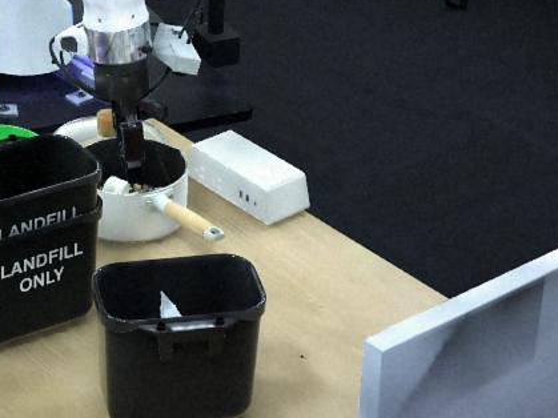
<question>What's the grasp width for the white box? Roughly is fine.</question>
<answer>The white box: about 0.1 m.</answer>
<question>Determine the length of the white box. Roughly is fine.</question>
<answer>close to 0.2 m</answer>
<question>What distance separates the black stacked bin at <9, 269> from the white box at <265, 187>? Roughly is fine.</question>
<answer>I'd say 0.5 m.</answer>
